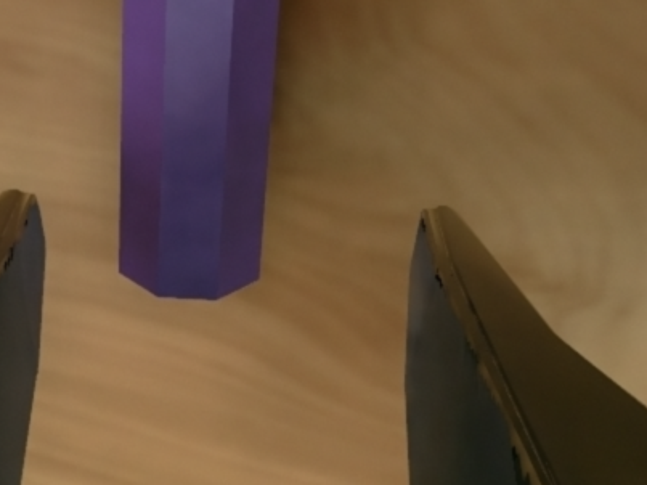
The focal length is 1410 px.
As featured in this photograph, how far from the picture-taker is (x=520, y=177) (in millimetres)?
179

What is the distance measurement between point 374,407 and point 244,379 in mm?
19

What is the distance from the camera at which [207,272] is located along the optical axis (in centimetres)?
15.4

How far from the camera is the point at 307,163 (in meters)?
0.176

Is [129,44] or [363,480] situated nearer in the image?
[129,44]

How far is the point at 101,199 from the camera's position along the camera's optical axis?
7.01 inches

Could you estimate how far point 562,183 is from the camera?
17.9cm

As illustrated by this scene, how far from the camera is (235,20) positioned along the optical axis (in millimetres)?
140

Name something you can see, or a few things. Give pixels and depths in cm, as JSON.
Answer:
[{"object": "sieve", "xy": [195, 142], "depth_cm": 14.6}]

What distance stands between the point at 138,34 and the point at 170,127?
0.010 metres

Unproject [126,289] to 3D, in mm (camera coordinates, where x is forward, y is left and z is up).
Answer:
(185, 26, -6)

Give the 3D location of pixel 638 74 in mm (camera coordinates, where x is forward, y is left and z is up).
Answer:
(172, -38, 20)

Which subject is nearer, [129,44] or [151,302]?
[129,44]

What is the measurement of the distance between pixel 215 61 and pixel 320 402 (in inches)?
2.66

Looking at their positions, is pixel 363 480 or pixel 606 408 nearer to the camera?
pixel 606 408

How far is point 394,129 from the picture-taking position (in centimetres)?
17.5

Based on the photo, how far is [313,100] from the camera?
0.172m

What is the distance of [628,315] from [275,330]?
0.154 ft
